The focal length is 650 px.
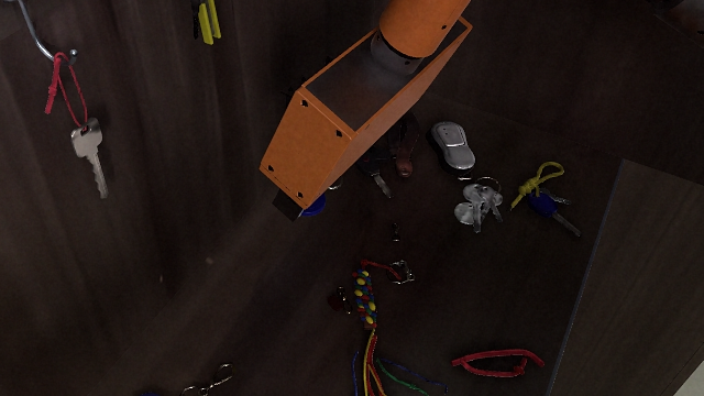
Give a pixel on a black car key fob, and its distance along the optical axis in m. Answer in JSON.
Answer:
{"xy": [366, 162], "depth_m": 0.765}

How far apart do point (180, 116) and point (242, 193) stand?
0.17 meters

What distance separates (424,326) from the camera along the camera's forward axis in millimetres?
624

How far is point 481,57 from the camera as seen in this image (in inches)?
31.91

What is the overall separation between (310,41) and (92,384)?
402mm

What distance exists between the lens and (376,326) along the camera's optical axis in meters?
0.62

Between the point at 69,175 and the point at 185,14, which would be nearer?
the point at 69,175

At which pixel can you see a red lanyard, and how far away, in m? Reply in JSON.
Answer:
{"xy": [473, 356], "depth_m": 0.592}

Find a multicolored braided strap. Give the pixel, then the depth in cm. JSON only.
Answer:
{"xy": [362, 281], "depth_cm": 64.3}

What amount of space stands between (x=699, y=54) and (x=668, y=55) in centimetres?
2.9

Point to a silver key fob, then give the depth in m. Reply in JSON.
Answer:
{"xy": [458, 162], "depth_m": 0.760}

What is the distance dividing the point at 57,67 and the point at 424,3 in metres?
0.21

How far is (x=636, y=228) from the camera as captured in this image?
34.14 inches

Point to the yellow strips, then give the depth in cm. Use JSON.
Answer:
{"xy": [213, 29], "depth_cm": 49.4}

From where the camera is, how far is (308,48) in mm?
705

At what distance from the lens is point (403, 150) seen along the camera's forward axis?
782 mm

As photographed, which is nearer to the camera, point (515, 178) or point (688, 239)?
point (515, 178)

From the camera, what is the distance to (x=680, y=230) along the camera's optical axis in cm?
83.7

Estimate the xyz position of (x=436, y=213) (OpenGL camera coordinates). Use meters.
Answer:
(0.094, -0.018, -0.727)

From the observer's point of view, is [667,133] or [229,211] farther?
[667,133]

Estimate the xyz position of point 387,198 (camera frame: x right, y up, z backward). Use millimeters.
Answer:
(41, -1, -740)

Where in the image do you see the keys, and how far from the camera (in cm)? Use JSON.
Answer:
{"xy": [546, 200], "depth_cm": 73.7}

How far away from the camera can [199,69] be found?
53.3 cm
